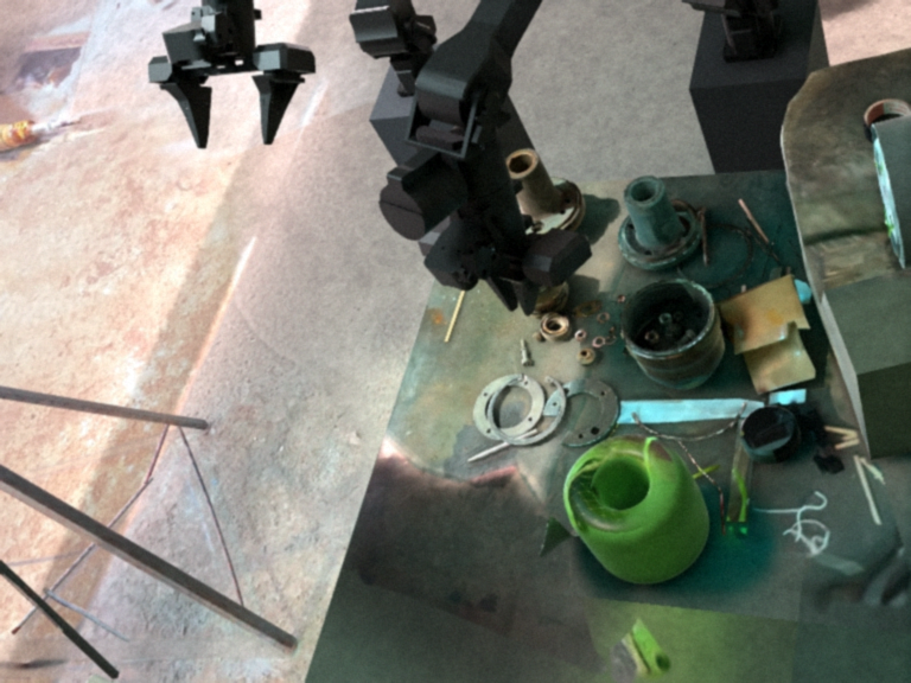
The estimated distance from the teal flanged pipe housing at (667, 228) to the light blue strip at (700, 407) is 21.2 centimetres.
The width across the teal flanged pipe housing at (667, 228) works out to 9.2 centimetres.
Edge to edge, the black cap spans 5.4 centimetres.
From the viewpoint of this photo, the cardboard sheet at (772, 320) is 112.0 centimetres away.
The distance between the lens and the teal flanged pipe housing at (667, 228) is 123.6 centimetres.
